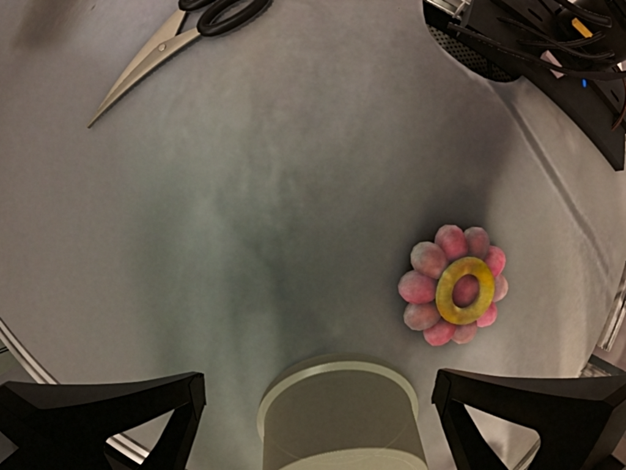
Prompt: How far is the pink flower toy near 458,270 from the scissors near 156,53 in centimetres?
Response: 22.2 centimeters or so.

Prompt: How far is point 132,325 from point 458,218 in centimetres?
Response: 21.8 centimeters or so.

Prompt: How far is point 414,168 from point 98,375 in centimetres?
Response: 27.1 centimeters or so.

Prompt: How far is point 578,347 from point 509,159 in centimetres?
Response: 18.6 centimeters or so.

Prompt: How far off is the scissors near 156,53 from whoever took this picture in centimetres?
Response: Around 13.6 centimeters.

